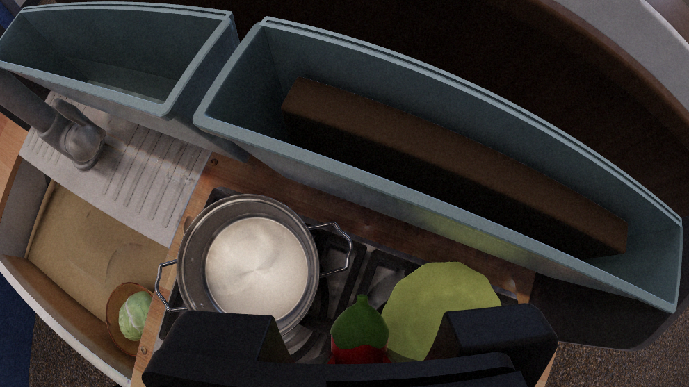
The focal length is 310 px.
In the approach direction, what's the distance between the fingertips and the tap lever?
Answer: 0.103 m.
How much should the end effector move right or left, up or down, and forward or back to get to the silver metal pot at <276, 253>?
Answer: 0.057 m left, 0.012 m up, 0.081 m forward.
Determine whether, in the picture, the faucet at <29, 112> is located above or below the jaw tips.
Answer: Above.
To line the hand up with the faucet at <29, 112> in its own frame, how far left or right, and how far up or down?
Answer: 0.279 m left, 0.148 m up.
